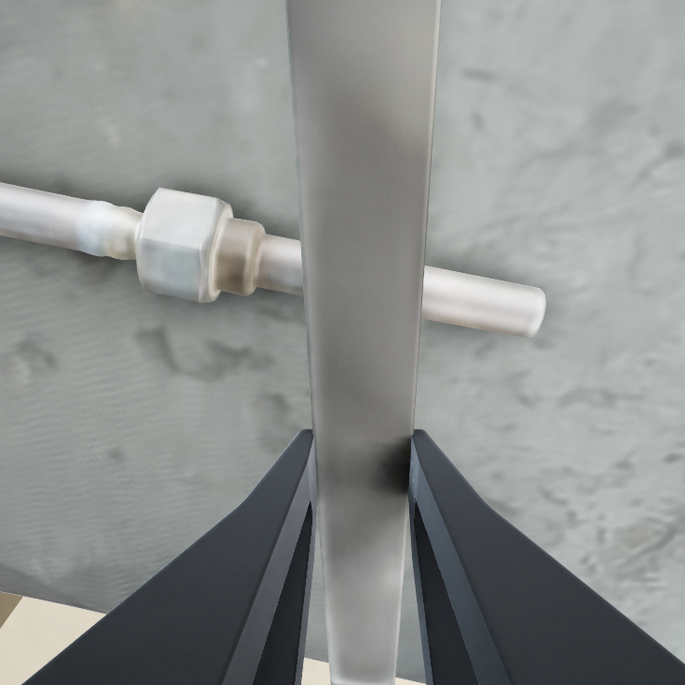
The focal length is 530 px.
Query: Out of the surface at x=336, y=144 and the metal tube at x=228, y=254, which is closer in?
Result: surface at x=336, y=144
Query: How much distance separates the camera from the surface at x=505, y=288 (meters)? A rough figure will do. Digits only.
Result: 0.13
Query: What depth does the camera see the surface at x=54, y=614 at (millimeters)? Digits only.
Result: 1532
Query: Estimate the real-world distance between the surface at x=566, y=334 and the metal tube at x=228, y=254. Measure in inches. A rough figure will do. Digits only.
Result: 4
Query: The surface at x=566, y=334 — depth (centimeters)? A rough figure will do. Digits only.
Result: 15
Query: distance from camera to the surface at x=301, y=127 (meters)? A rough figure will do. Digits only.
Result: 0.08
